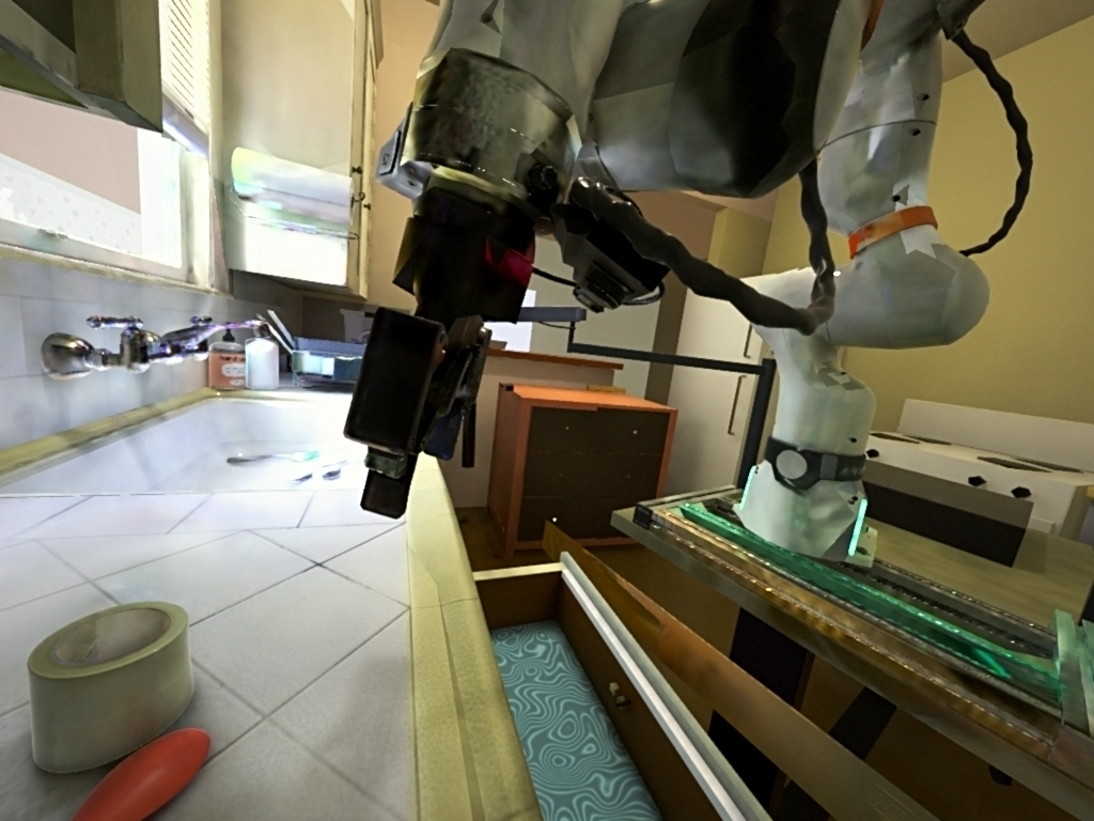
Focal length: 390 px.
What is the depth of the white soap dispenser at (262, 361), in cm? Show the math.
Actual size ≈ 14.3 cm
Opposite edges: (262, 339), (262, 388)
Size in pixels = 388 − 339 = 49 px
Distance = focal length × actual size / size in pixels = 390 × 14.3 / 49 = 113.8 cm
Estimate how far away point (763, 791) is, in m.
0.546
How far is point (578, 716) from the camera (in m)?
0.448
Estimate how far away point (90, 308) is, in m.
0.648
